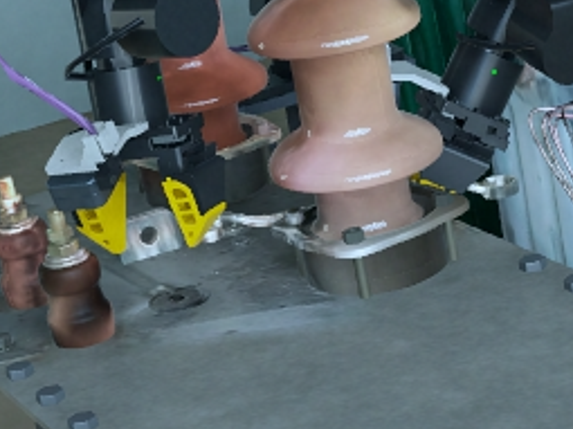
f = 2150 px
(1) If I'm looking through this camera, how far away is the spot at x=93, y=52, in feet? Just the number.
Solution: 5.0
(2) what depth is the small brown bushing at x=77, y=275 at
Give it in feet. Just the number.
Solution: 5.2
(3) Depth-wise, how much farther is the spot at x=464, y=23 than the spot at x=315, y=243, in feet? Just the number.
Solution: 3.3
(4) Let me know whether the large tan ceramic bushing at x=351, y=122 is farther from the camera than 3 feet.
Solution: Yes.
(5) Which is at less depth: the spot at x=455, y=405 or the spot at x=16, y=331?
Solution: spot at x=455, y=405
